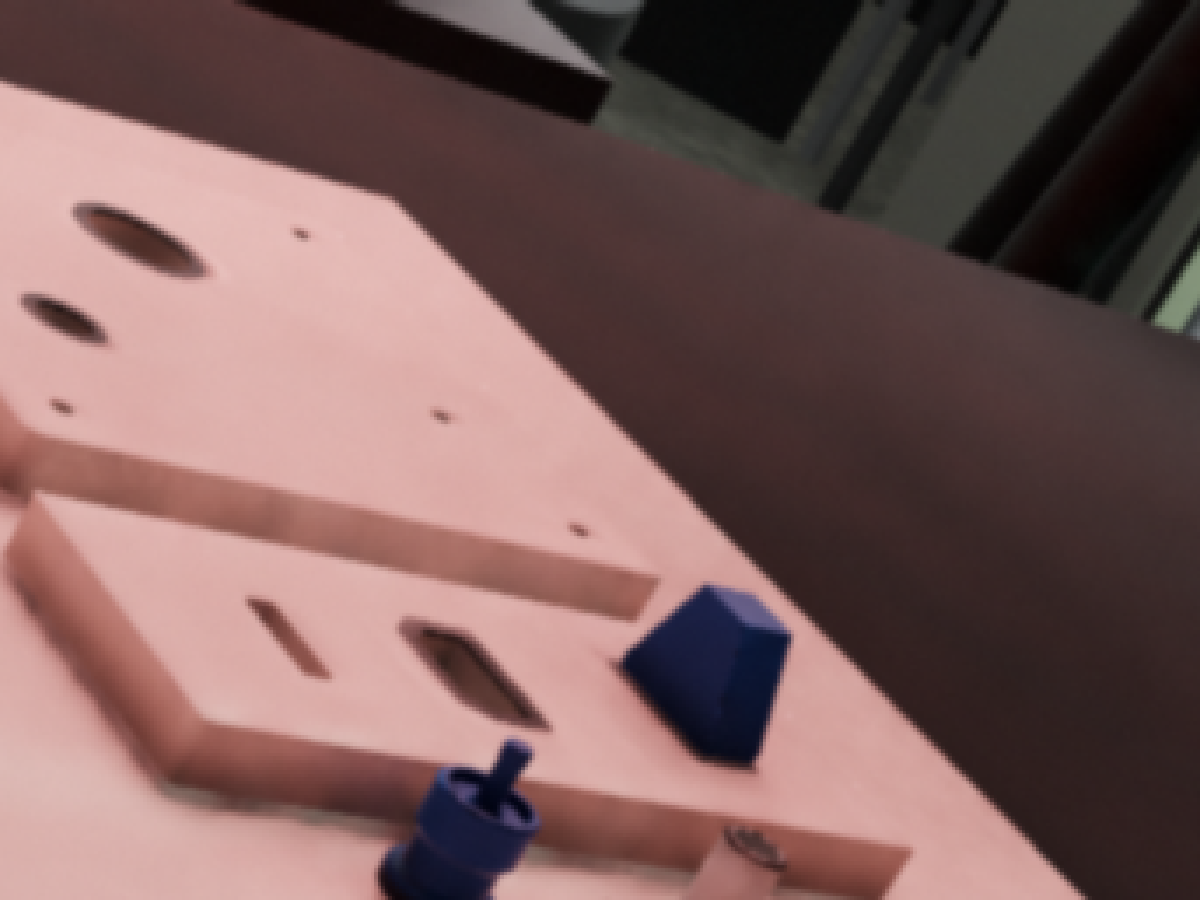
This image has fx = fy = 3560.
Compared to 0.034 m, is the small blue block at (715, 705) wider? (yes/no)
No.
Give me the range from the camera to the small blue block at (715, 705).
The distance from the camera to the small blue block at (715, 705) is 0.453 m.
Please estimate how far the small blue peg at (491, 842) lies from the small blue block at (715, 705).
The real-world distance between the small blue peg at (491, 842) and the small blue block at (715, 705) is approximately 0.073 m.
